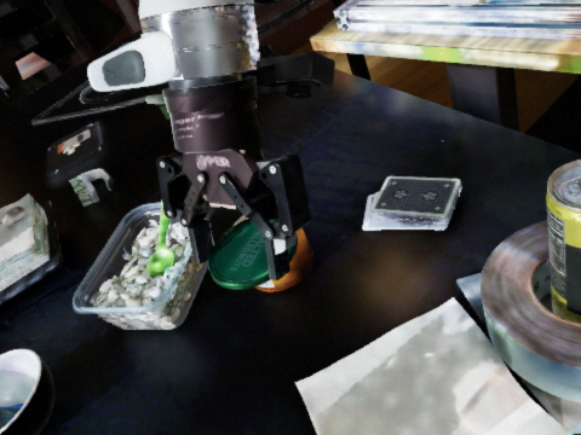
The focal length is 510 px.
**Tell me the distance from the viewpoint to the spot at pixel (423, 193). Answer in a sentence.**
It's 58.9 cm away.

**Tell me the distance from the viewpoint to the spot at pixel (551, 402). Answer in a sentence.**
It's 39.6 cm away.

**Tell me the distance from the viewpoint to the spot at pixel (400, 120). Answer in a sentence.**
It's 75.3 cm away.

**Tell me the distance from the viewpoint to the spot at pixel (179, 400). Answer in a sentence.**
It's 51.7 cm away.

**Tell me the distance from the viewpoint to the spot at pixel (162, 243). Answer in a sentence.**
It's 63.4 cm away.

